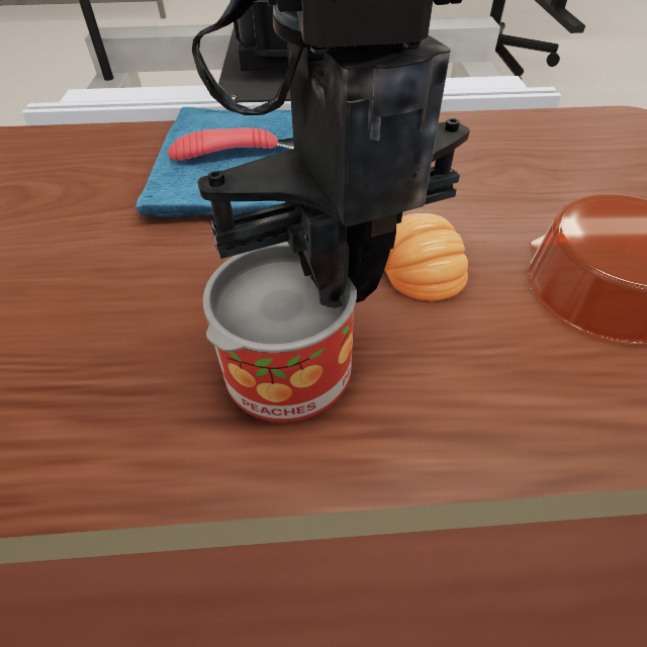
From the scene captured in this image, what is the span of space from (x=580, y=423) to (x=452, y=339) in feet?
0.24

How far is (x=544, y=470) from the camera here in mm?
208

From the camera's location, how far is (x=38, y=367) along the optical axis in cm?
24.8

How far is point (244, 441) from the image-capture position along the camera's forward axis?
0.22 metres

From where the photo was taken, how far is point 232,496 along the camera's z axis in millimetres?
202

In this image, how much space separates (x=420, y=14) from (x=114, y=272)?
0.25 metres

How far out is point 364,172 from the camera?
5.22 inches

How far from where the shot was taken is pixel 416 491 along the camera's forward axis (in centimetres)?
20.2

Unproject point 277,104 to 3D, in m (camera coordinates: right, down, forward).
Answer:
(-0.013, -0.064, 0.139)

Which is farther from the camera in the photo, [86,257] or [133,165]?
[133,165]

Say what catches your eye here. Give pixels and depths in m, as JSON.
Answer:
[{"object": "orange pumpkin", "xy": [436, 263], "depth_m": 0.265}, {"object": "red handled fork", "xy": [202, 139], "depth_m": 0.346}]

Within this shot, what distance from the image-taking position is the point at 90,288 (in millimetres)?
286

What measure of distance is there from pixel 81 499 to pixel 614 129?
0.47m

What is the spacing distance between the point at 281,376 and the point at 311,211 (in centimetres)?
6.8

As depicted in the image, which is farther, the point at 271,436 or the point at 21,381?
the point at 21,381

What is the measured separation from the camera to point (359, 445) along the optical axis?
0.22 m

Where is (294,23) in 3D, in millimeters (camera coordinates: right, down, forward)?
(-7, -77, 123)
